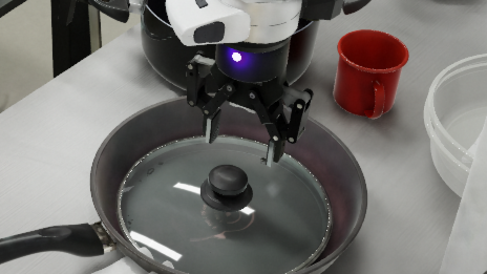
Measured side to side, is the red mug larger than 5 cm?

Yep.

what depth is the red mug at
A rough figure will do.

144 cm.

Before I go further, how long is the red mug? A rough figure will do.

12 cm.

